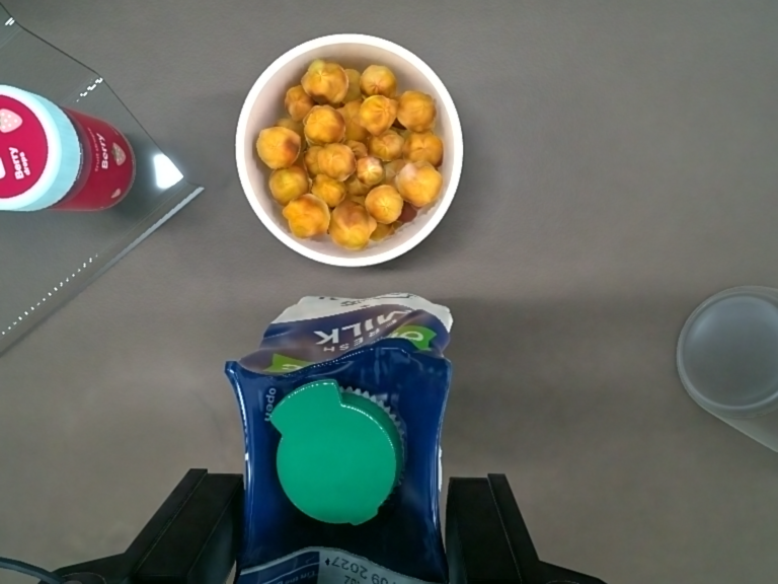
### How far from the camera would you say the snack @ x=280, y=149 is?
Roughly 312 millimetres

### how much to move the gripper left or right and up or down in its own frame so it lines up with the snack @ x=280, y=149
Left 48 millimetres; up 111 millimetres

